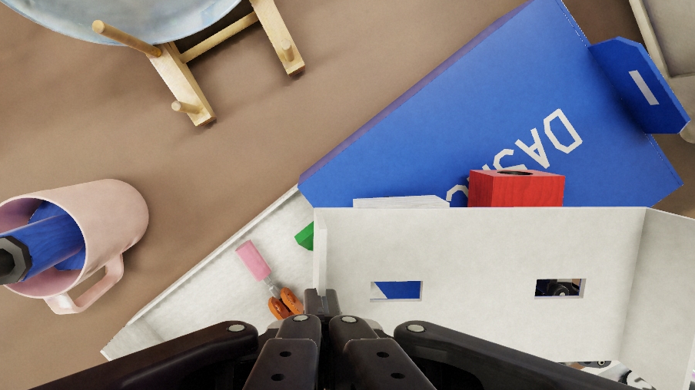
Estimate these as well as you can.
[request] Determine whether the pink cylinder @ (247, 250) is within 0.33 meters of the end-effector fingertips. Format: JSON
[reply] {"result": true}
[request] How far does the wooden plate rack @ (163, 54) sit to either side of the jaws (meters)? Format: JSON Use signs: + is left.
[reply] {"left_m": 0.133}
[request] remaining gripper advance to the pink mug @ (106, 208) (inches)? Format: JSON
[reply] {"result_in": 5.1}
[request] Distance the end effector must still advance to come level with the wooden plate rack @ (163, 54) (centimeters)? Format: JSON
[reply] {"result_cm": 12.4}
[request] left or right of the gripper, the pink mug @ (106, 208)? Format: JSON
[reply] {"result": "left"}
